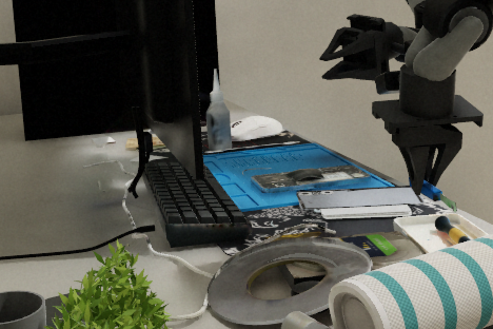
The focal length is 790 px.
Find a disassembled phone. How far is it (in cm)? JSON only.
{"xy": [260, 182], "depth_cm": 114.7}
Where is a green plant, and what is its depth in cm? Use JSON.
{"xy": [123, 307], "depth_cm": 54.1}
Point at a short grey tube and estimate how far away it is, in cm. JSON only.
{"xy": [304, 328], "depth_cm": 64.7}
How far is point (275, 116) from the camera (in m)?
2.150
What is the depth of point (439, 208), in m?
1.006
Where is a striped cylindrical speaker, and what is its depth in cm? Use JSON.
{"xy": [464, 304], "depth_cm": 63.0}
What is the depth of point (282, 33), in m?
2.132
